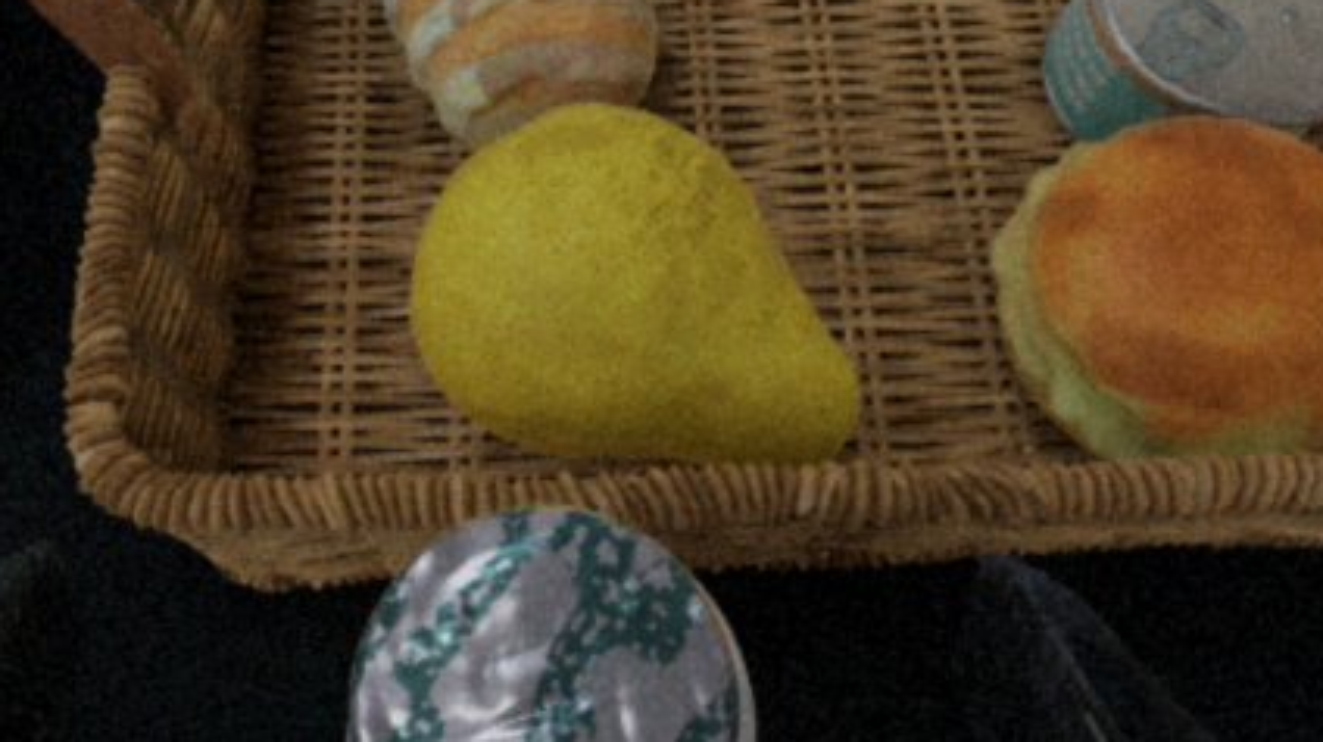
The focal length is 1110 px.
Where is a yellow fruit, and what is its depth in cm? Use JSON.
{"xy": [638, 322], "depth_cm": 17.6}
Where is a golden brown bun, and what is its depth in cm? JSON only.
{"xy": [1196, 238], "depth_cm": 19.4}
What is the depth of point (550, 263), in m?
0.175
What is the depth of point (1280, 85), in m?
0.228
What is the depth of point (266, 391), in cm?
23.7
